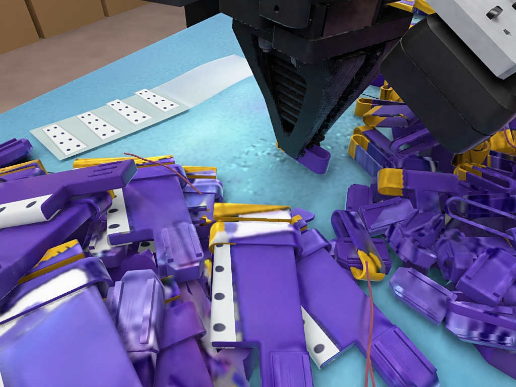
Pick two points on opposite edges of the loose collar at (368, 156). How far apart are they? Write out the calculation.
True size ≈ 1.4 cm
Edges: (360, 165), (377, 148)
Apparent size = √((377 − 360)² + (165 − 148)²) = 24 px
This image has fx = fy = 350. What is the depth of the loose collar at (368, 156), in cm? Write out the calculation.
Distance = focal length × true size ÷ apparent size = 350 × 1.4 ÷ 24 = 20.4 cm
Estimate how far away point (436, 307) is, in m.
0.140
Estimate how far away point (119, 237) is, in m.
0.137
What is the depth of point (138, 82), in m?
0.308
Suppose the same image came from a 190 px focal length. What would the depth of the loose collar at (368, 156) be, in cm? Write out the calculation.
Distance = focal length × true size ÷ apparent size = 190 × 1.4 ÷ 24 = 11.1 cm
